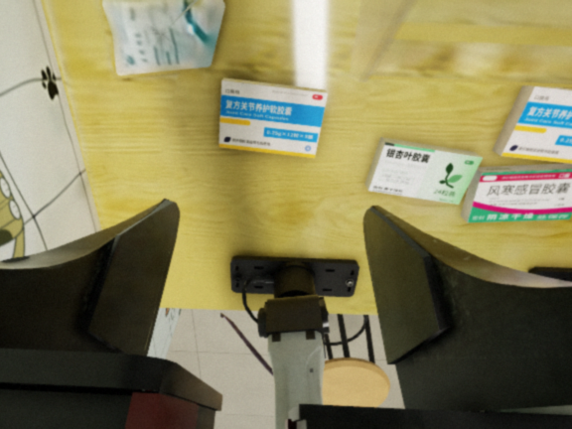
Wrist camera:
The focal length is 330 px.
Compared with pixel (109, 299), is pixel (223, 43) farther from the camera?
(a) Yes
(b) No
a

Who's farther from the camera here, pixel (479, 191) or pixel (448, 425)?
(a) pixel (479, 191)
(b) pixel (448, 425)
a

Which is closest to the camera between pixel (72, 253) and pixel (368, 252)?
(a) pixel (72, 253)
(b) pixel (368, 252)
a

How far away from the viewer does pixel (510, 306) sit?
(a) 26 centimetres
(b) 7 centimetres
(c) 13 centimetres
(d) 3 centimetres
b

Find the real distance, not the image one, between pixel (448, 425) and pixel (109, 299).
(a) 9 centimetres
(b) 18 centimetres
a

